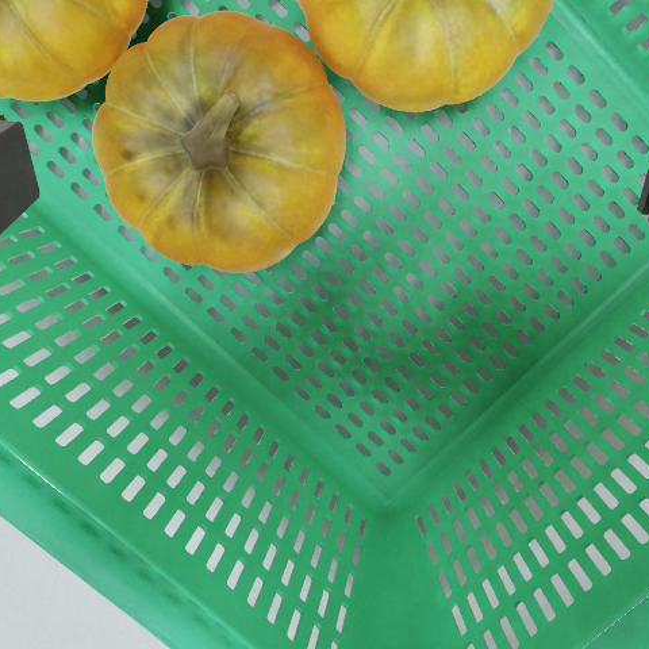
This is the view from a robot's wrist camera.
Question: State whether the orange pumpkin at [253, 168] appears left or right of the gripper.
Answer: left

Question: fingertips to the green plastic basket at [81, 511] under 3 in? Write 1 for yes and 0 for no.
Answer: 0

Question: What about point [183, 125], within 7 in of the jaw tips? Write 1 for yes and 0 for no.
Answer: 1

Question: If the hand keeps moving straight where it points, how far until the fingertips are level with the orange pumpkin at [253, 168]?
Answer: 3.6 in

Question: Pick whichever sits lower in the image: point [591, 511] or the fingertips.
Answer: point [591, 511]

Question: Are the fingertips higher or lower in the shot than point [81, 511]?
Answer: higher

